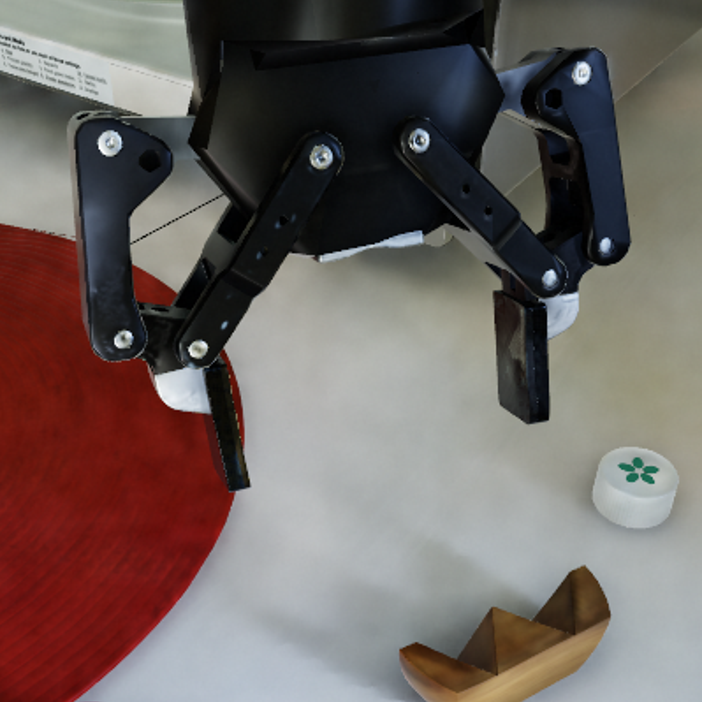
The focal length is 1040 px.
**Tell me the distance from the viewpoint to the white bottle cap @ (650, 484). Answer in a sentence.**
The white bottle cap @ (650, 484) sits about 381mm away.

**How far is the point at (71, 664) from me, looking through this camera? Tell me briefly.**
324mm from the camera.

**What's the depth of the point at (474, 180) in this frame? Tell me briefly.**
274mm.

**Estimate how far from the lens the point at (310, 222) is. Answer in a sentence.**
I'd say 271mm.

